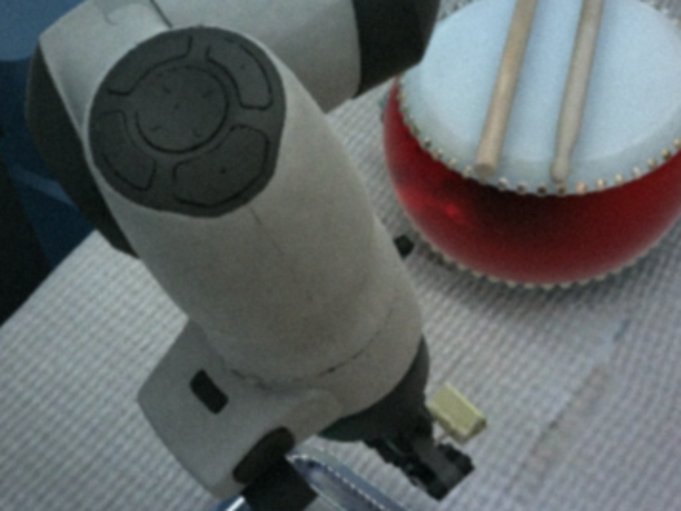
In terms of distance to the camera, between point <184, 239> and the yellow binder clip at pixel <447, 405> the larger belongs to the yellow binder clip at pixel <447, 405>.
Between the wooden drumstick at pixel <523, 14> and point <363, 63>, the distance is 39.0 cm.
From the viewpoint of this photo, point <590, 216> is 78.8 cm away.
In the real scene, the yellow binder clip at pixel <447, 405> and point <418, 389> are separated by 14.0 cm, point to point.
